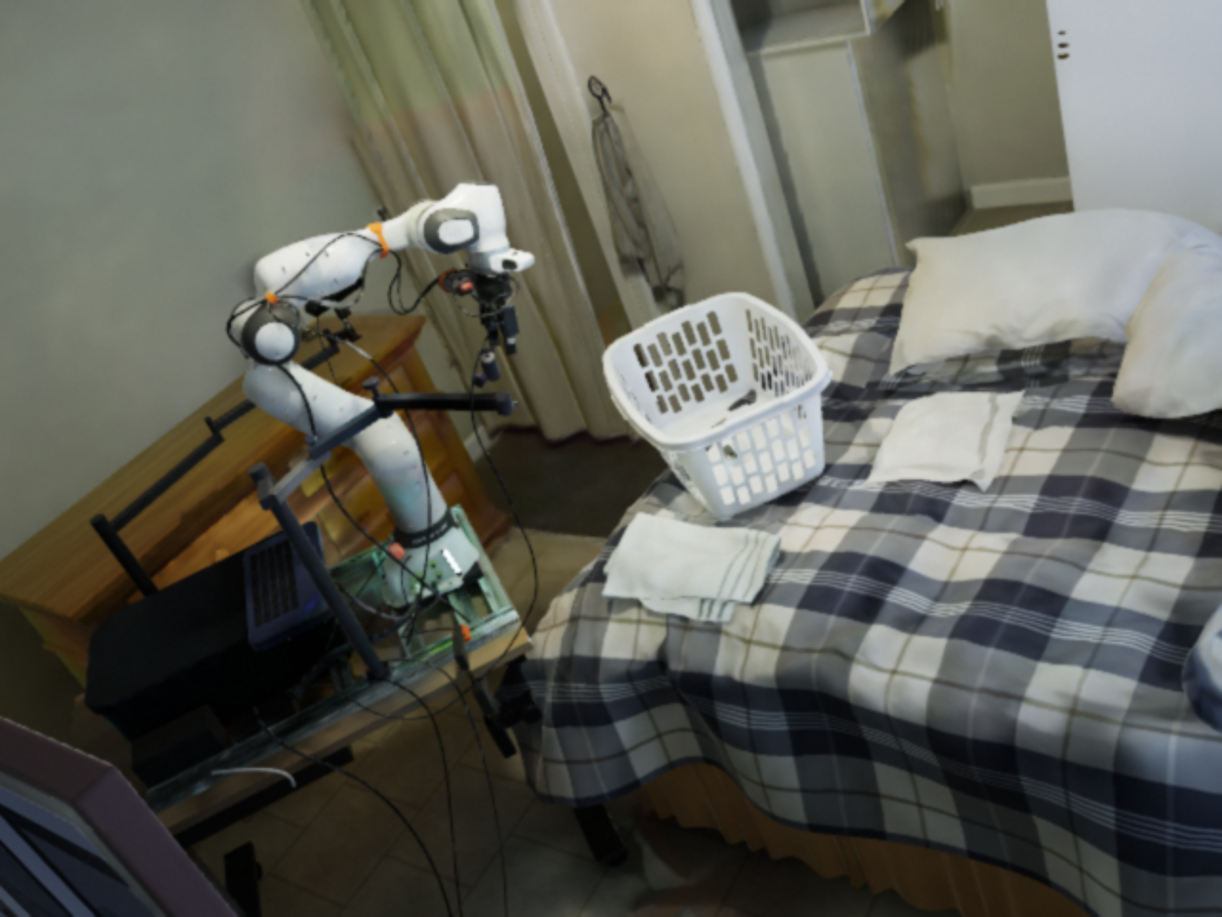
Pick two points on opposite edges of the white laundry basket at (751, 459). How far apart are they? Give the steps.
True span: about 40.5 cm
Edges: (652, 444), (818, 351)
Apparent span = sqrt((818 - 652)^2 + (444 - 351)^2) = 190 px
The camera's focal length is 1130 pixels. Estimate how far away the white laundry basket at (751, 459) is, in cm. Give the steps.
Depth = focal length * true span / apparent span = 1130 * 40.5 / 190 = 240.9 cm
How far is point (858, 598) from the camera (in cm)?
203.3
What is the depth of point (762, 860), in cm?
250.1
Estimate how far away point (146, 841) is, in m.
0.437
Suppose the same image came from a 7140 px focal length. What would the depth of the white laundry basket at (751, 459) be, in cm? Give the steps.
Depth = focal length * true span / apparent span = 7140 * 40.5 / 190 = 1521.9 cm
